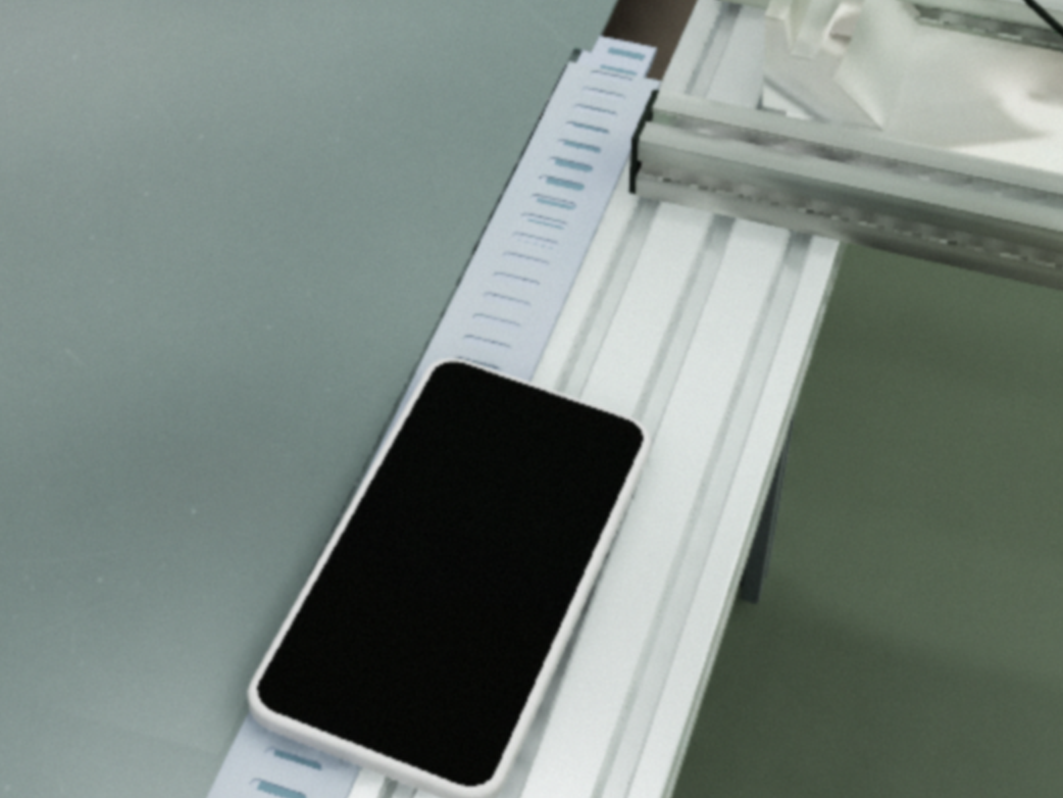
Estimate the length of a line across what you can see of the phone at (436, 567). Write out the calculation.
Real size ~ 8.2 cm
Edge pixels: (339, 525), (572, 627)
Size in pixels = sqrt((572 - 339)**2 + (627 - 525)**2) = 254 px
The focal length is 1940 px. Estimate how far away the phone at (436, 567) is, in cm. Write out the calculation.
Distance = focal length * real size / size in pixels = 1940 * 8.2 / 254 = 62.6 cm
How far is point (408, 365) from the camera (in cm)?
69.4
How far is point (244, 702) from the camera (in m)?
0.601
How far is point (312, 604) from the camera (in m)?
0.610
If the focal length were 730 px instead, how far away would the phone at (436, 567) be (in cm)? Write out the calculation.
Distance = focal length * real size / size in pixels = 730 * 8.2 / 254 = 23.6 cm
